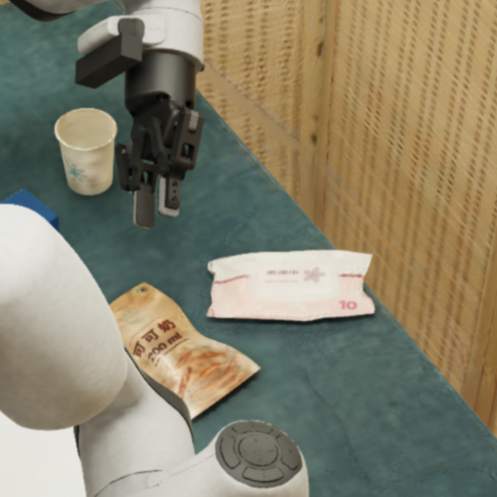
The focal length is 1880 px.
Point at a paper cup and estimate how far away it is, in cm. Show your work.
Position in the image: (82, 145)
Opposite edges: (85, 108), (85, 195)
Size in pixels = 195 - 108 = 87 px
Physical size ≈ 10.3 cm
Distance from the camera = focal length · physical size / size in pixels = 1880 · 10.3 / 87 = 222.6 cm
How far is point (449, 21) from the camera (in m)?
2.379
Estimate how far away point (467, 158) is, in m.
2.454
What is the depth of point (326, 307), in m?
2.088
